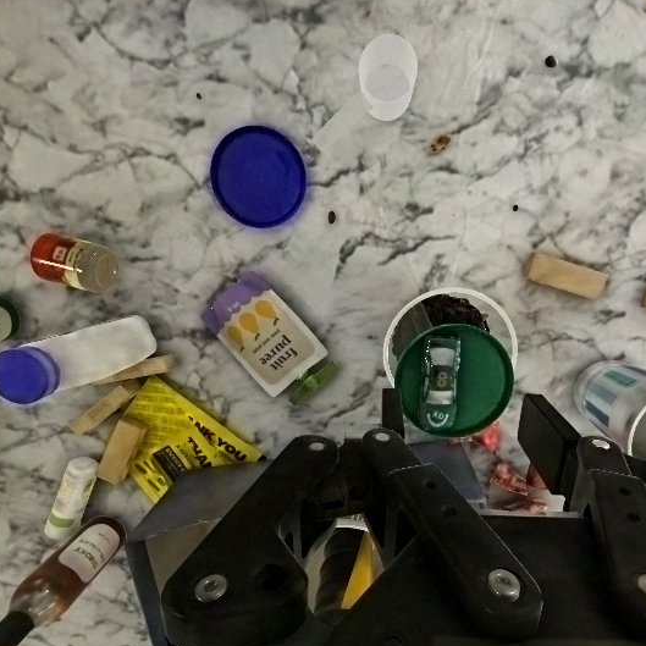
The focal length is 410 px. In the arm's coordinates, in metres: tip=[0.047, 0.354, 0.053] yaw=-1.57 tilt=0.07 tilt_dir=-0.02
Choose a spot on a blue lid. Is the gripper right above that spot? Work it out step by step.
Blue lid: pixel (252, 189)
Spot straight below the gripper: (423, 341)
Error right in the picture ≈ -0.154 m
Error up in the picture ≈ 0.113 m
Picture right, in the arm's axes = (cos(yaw), sin(yaw)) = (cos(-1.57), sin(-1.57)) = (0.001, -1.000)
Picture up, in the arm's axes = (-sin(yaw), cos(yaw)) = (1.000, 0.001)
Move = error right × picture right + error up × picture up = -0.154 × (0.001, -1.000) + 0.113 × (1.000, 0.001) = (0.113, 0.154) m
Target = tip + move = (0.047, 0.354) + (0.113, 0.154) = (0.160, 0.508) m
Distance to move = √(0.113² + 0.154²) = 0.191 m
Lined up (within 0.02 m)? 0.191 ≥ 0.02, so no
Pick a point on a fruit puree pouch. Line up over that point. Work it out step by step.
Fruit puree pouch: pixel (269, 323)
Spot straight below the gripper: (423, 341)
Error right in the picture ≈ -0.136 m
Error up in the picture ≈ -0.008 m (as if seen from straight overhead; perspective puts the point's pixel above the landing spot)
Picture right, in the arm's axes = (cos(yaw), sin(yaw)) = (cos(-1.57), sin(-1.57)) = (0.001, -1.000)
Picture up, in the arm's axes = (-sin(yaw), cos(yaw)) = (1.000, 0.001)
Move = error right × picture right + error up × picture up = -0.136 × (0.001, -1.000) + (-0.008) × (1.000, 0.001) = (-0.008, 0.136) m
Target = tip + move = (0.047, 0.354) + (-0.008, 0.136) = (0.039, 0.490) m
Distance to move = √((-0.008)² + 0.136²) = 0.136 m
Lined up before moving (within 0.02 m)? 0.136 ≥ 0.02, so no
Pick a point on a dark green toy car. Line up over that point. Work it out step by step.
Dark green toy car: pixel (442, 412)
Spot straight below the gripper: (423, 341)
Error right in the picture ≈ 0.016 m
Error up in the picture ≈ -0.049 m
Picture right, in the arm's axes = (cos(yaw), sin(yaw)) = (cos(-1.57), sin(-1.57)) = (0.001, -1.000)
Picture up, in the arm's axes = (-sin(yaw), cos(yaw)) = (1.000, 0.001)
Move = error right × picture right + error up × picture up = 0.016 × (0.001, -1.000) + (-0.049) × (1.000, 0.001) = (-0.049, -0.016) m
Target = tip + move = (0.047, 0.354) + (-0.049, -0.016) = (-0.002, 0.338) m
Distance to move = √((-0.049)² + (-0.016)²) = 0.052 m
Lined up before moving (within 0.02 m)? 0.052 ≥ 0.02, so no
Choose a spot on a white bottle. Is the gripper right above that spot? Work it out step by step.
White bottle: pixel (130, 336)
Spot straight below the gripper: (423, 341)
Error right in the picture ≈ -0.253 m
Error up in the picture ≈ -0.021 m
Picture right, in the arm's axes = (cos(yaw), sin(yaw)) = (cos(-1.57), sin(-1.57)) = (0.001, -1.000)
Picture up, in the arm's axes = (-sin(yaw), cos(yaw)) = (1.000, 0.001)
Move = error right × picture right + error up × picture up = -0.253 × (0.001, -1.000) + (-0.021) × (1.000, 0.001) = (-0.021, 0.253) m
Target = tip + move = (0.047, 0.354) + (-0.021, 0.253) = (0.026, 0.607) m
Distance to move = √((-0.021)² + 0.253²) = 0.254 m
Lined up (within 0.02 m)? 0.254 ≥ 0.02, so no
